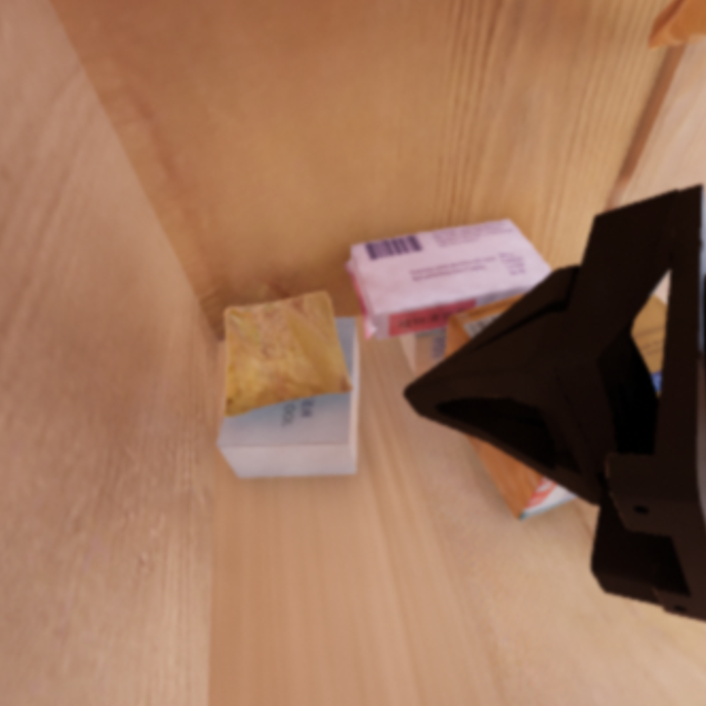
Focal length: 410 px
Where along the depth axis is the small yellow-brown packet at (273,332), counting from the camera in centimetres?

22.6

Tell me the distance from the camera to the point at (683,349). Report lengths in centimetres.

7.2

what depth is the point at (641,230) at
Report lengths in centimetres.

10.8

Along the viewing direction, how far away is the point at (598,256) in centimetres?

11.1

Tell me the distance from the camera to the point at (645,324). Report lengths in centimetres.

17.9

